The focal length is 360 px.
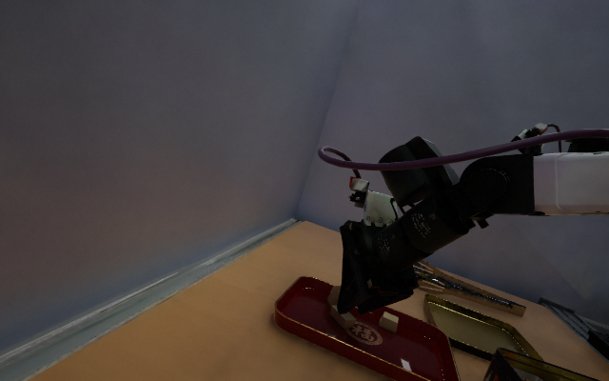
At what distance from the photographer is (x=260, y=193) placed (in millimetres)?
775

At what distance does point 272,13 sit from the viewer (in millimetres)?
564

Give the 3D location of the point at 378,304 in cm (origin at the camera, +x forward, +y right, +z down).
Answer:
(48.9, 10.1, 15.6)

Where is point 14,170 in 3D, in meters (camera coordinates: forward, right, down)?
(0.262, -0.212, -0.015)

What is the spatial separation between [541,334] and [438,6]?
0.879 metres

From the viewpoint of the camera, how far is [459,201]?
14.17 inches

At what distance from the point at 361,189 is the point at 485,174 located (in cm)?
19.2

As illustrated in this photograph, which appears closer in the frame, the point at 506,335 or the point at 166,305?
the point at 166,305

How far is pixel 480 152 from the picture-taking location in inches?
10.16

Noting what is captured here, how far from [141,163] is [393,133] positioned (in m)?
0.832

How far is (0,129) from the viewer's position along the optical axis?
244mm

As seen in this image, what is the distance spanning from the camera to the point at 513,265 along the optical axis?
102.1 cm

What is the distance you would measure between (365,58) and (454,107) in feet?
0.975

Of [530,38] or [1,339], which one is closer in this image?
[1,339]

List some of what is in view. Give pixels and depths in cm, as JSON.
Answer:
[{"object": "white chocolate block", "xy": [346, 317], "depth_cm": 50.0}]

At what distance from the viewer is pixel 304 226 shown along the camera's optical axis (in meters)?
1.022

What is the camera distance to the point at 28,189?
0.907 feet

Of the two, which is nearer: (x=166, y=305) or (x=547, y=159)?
(x=547, y=159)
